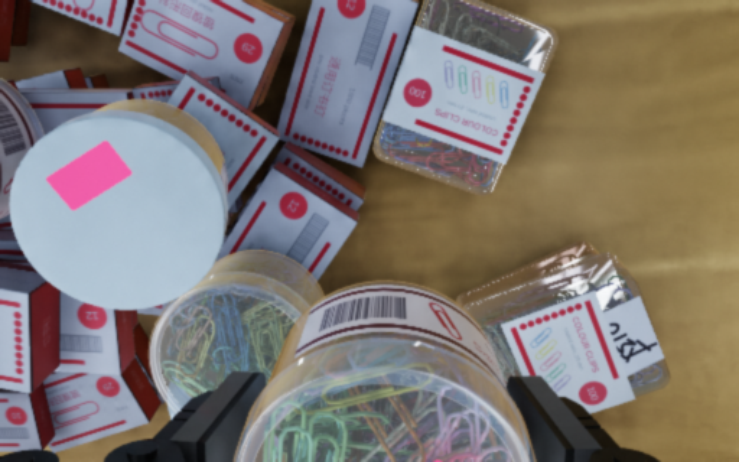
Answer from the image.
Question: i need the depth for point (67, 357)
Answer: 9.2 inches

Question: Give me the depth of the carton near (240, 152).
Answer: 8.9 inches

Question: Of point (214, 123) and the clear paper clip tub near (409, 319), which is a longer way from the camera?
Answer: point (214, 123)

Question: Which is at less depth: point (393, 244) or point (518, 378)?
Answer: point (518, 378)

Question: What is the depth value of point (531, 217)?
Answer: 11.0 inches

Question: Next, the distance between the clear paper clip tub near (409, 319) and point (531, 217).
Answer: 6.3 inches

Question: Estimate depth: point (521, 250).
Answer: 11.2 inches

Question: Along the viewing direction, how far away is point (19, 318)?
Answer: 8.2 inches

